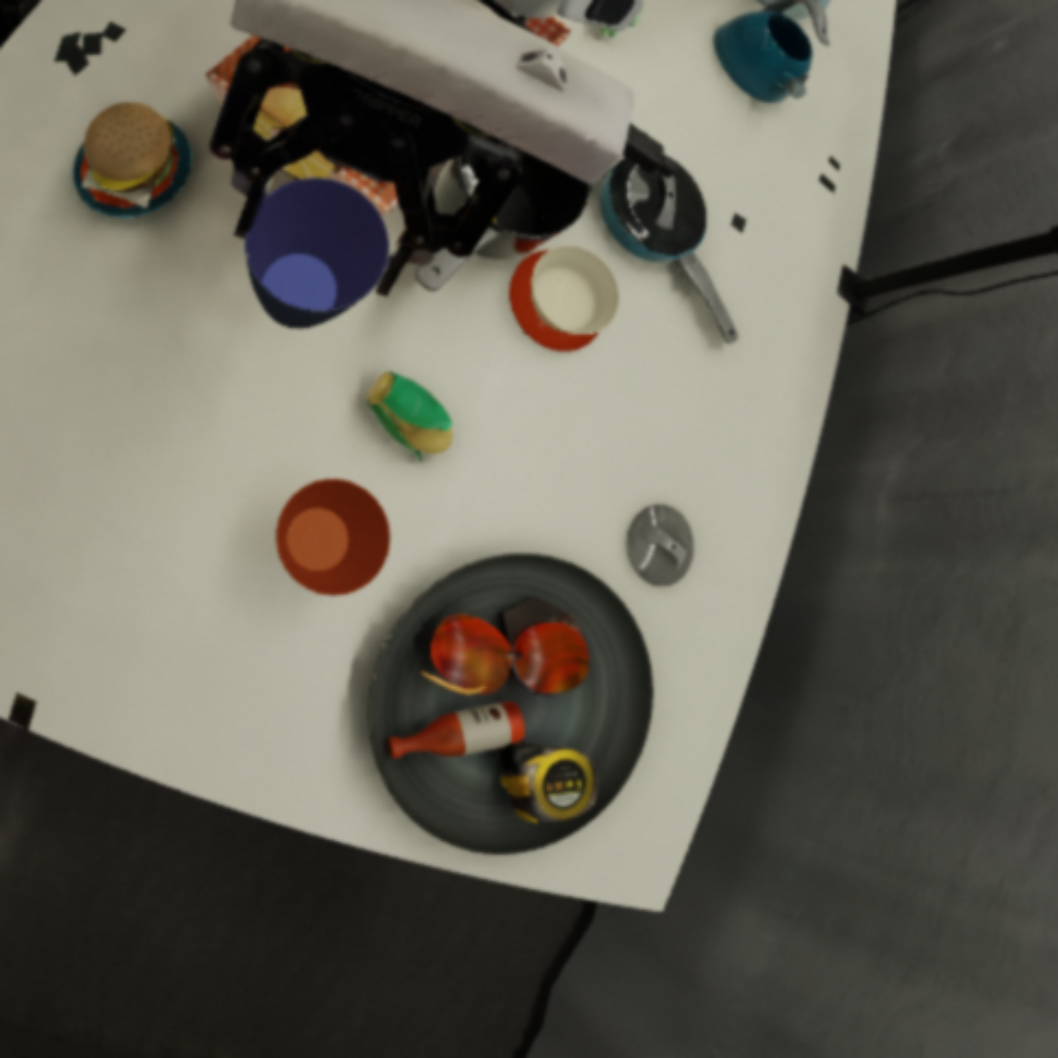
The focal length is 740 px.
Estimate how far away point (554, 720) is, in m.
0.625
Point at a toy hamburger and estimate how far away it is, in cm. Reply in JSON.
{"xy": [112, 154], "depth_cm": 42.2}
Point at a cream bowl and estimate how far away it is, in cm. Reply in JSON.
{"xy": [580, 280], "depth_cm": 63.5}
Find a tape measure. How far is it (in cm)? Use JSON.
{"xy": [525, 768], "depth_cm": 57.0}
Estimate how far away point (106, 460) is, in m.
0.486
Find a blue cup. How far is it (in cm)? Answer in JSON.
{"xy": [291, 265], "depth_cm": 42.2}
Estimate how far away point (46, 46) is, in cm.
44.4
